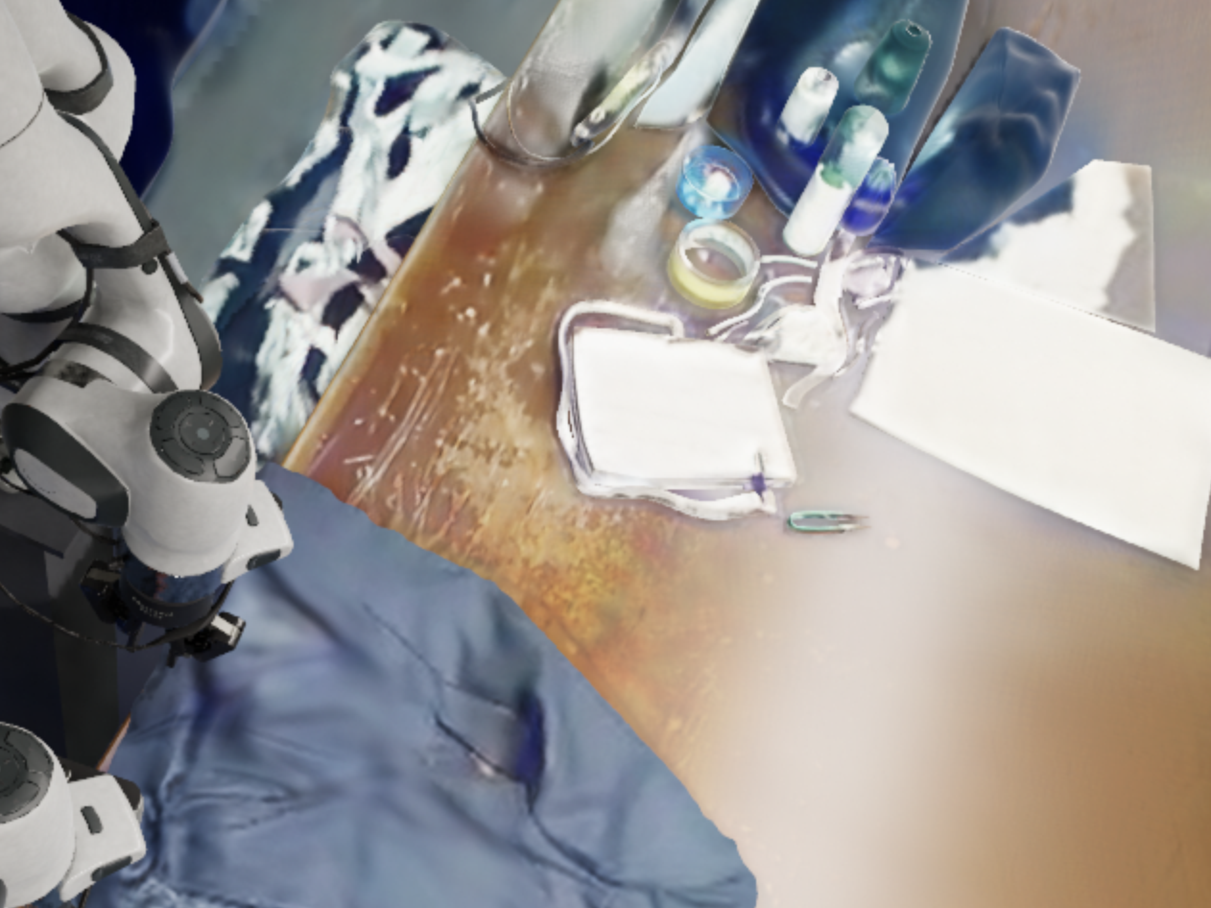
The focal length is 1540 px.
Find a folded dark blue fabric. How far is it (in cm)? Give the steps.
Pixel: (1020, 102)
Edges: (933, 132), (1028, 191)
Apparent size = √((1028 - 933)² + (191 - 132)²) = 112 px
Physical size ≈ 13.7 cm
Depth = focal length × physical size / apparent size = 1540 × 13.7 / 112 = 188.4 cm
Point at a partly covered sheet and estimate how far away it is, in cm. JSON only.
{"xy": [1108, 244], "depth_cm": 190.2}
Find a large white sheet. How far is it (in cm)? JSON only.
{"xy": [987, 354], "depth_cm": 176.9}
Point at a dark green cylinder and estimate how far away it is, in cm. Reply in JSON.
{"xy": [899, 56], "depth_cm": 178.5}
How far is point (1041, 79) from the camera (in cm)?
193.6
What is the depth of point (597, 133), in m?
1.767
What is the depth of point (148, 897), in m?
1.262
